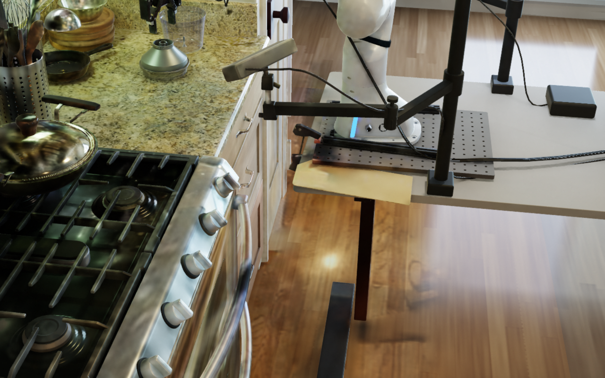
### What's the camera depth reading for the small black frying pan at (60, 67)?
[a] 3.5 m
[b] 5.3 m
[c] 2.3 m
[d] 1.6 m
[c] 2.3 m

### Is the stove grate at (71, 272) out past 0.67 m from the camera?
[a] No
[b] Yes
[b] Yes

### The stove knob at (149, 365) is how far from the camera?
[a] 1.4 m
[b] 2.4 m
[a] 1.4 m

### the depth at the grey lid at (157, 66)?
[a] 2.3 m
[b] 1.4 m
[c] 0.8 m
[a] 2.3 m

